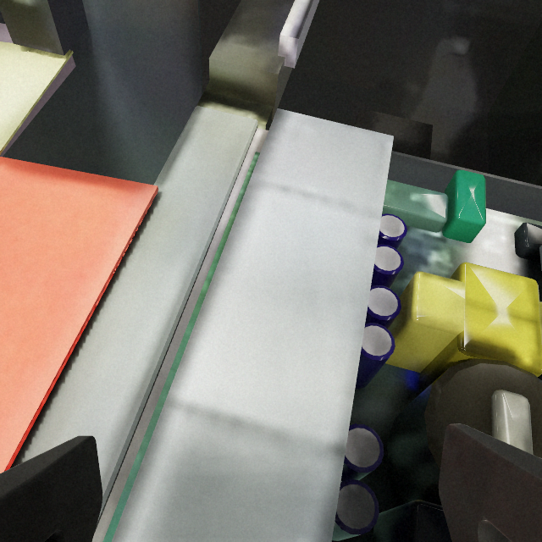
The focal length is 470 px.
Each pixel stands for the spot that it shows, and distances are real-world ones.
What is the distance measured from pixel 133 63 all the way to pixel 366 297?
0.913 ft

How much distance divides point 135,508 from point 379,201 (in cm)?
13.9

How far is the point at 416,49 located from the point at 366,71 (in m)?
0.14

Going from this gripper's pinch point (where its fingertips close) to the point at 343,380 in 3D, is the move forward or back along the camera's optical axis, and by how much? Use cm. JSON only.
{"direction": "forward", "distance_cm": 6.7}

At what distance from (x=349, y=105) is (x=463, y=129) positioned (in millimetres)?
312

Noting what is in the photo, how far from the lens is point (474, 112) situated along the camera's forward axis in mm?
1290

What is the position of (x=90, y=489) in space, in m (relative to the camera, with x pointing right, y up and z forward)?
(-0.030, -0.036, 0.077)

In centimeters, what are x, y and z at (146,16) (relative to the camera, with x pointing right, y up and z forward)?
(-8.4, 17.1, 31.3)

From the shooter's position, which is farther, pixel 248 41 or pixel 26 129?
pixel 26 129

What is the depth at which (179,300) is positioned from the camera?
23.1 centimetres

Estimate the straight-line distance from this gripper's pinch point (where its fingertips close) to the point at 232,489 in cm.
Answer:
5.5

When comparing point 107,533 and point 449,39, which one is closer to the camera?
point 107,533

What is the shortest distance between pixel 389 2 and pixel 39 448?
4.024 ft

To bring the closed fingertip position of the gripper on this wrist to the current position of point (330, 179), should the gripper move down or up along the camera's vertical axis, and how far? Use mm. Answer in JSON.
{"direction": "up", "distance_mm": 71}

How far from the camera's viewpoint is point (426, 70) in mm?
1227

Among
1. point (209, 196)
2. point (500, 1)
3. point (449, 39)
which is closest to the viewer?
point (209, 196)

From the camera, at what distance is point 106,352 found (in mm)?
213

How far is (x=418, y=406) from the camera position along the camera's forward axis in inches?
7.03

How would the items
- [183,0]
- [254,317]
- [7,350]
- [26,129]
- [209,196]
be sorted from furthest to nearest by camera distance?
[26,129]
[183,0]
[209,196]
[7,350]
[254,317]

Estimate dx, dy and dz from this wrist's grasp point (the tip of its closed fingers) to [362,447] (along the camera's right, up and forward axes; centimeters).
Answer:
(3.3, -3.0, 8.6)

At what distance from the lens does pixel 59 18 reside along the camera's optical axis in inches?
11.64

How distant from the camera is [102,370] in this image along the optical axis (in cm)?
20.9

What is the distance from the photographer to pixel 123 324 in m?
0.22

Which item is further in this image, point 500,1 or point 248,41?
point 500,1

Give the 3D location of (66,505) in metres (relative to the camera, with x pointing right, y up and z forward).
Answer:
(-0.030, -0.034, 0.068)

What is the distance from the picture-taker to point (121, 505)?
7.15 inches
